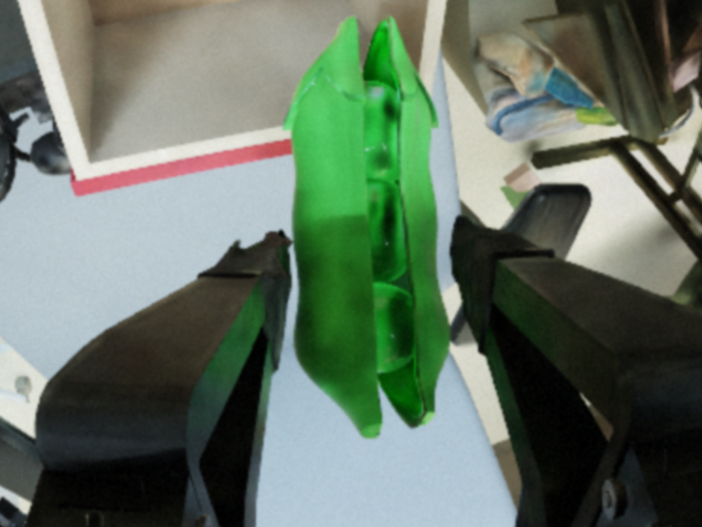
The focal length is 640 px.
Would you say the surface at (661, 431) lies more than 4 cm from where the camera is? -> yep
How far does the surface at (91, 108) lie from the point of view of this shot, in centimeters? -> approx. 19.1 cm
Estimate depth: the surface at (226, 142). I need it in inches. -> approx. 7.3 in
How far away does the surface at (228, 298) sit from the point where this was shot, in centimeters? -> approx. 10.2 cm
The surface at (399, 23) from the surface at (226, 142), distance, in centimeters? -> approx. 6.5 cm
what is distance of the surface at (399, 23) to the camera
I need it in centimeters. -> approx. 19.0 cm
